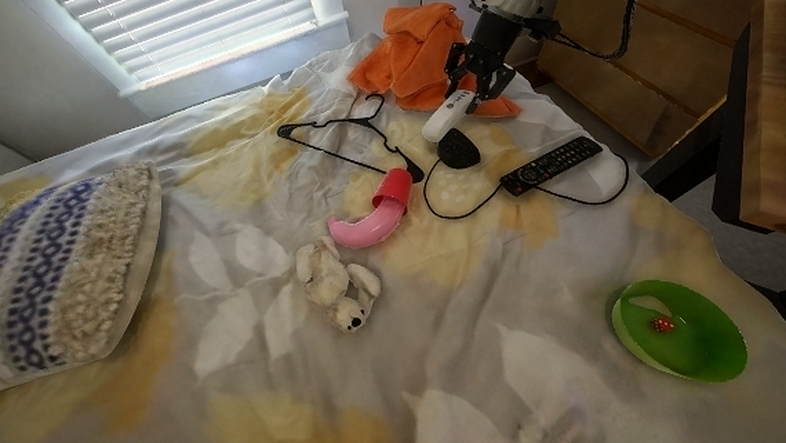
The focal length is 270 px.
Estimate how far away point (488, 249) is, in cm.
48.3
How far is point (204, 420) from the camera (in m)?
0.444
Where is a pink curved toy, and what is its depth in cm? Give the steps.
Pixel: (386, 225)
Edge pixels: (334, 238), (403, 211)
Size in the image = √((403 - 334)² + (238 - 211)²) = 74 px
True size ≈ 15.1 cm
Distance from the camera = focal length × true size / size in the image = 270 × 15.1 / 74 = 55.1 cm
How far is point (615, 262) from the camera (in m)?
0.432
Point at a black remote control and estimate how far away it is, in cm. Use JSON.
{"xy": [570, 155], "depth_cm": 53.9}
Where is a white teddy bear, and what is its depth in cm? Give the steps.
Pixel: (324, 258)
Edge pixels: (301, 247), (369, 314)
Size in the image = √((369 - 301)² + (314 - 247)²) = 95 px
True size ≈ 17.5 cm
Distance from the camera = focal length × true size / size in the image = 270 × 17.5 / 95 = 49.7 cm
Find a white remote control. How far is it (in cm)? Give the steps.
Pixel: (448, 115)
Edge pixels: (425, 137), (471, 91)
Size in the image = √((471 - 425)² + (137 - 91)²) = 65 px
True size ≈ 13.9 cm
Distance from the camera = focal length × true size / size in the image = 270 × 13.9 / 65 = 57.7 cm
